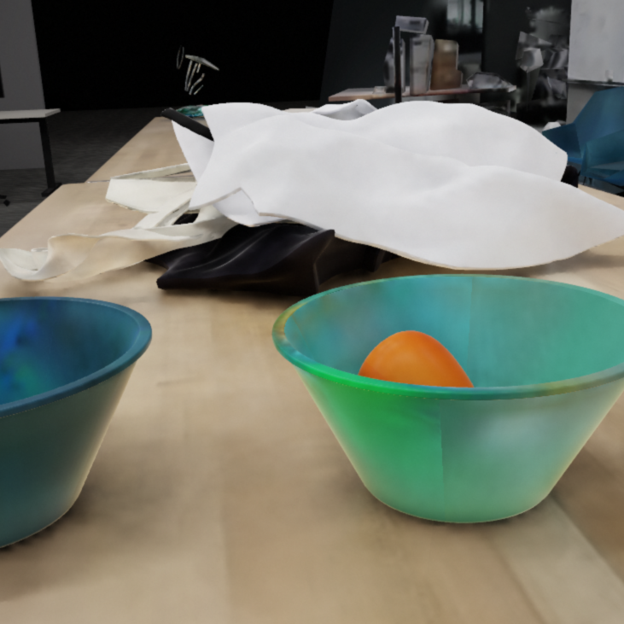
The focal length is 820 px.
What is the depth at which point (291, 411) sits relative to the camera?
13.32 inches

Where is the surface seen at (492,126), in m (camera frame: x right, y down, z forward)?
(0.138, -0.142, 0.627)

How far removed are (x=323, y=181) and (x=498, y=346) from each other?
0.249 meters

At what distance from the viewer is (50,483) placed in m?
0.242

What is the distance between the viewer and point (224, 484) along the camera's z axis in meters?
0.281

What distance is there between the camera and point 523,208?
53.3 cm

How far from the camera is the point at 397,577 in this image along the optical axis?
226mm

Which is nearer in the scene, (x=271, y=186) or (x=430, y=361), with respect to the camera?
(x=430, y=361)

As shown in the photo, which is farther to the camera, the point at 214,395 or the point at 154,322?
the point at 154,322

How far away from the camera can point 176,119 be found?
2.108 ft

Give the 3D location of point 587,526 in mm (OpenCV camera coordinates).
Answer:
(83, 65, 246)

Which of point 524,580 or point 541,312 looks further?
point 541,312

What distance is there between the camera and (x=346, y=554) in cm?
23.8

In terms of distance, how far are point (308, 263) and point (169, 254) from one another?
15.6 cm

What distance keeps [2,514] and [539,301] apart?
194mm

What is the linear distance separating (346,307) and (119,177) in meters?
0.424

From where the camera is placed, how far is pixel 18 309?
1.015 ft
